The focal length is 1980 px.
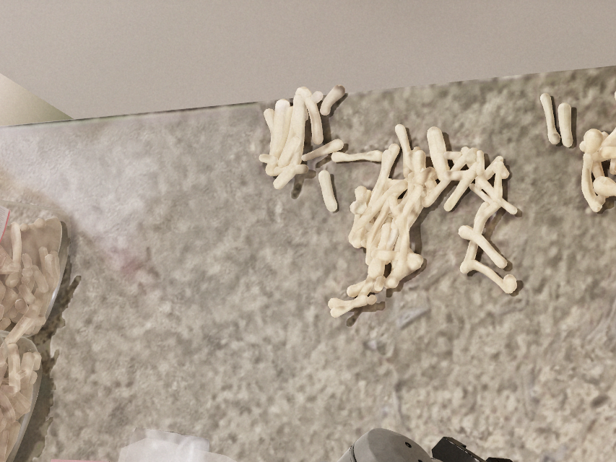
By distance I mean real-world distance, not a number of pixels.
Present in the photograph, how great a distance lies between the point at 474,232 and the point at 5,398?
64.5 centimetres

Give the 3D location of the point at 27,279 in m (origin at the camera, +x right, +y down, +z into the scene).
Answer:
(-0.353, 0.061, 2.500)

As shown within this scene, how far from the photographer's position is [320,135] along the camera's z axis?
2.367 meters

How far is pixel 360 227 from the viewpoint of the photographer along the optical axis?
89.09 inches

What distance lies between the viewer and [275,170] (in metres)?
2.400

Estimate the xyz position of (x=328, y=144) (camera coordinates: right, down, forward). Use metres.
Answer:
(0.025, -0.102, 2.352)

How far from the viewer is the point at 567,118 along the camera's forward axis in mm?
2152

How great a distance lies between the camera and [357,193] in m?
2.299

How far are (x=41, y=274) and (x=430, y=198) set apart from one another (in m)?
0.564

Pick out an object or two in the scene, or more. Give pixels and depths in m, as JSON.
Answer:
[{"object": "loose snack stick", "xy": [325, 181], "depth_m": 2.339}]

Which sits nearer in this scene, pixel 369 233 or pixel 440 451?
pixel 440 451

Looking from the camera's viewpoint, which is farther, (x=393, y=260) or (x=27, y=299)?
(x=27, y=299)

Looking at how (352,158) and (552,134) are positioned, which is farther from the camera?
(352,158)

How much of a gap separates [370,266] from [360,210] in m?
0.071

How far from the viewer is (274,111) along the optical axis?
2.437 m

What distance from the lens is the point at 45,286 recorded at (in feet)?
8.270

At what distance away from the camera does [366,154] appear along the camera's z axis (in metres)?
2.315

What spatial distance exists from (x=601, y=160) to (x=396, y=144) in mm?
293
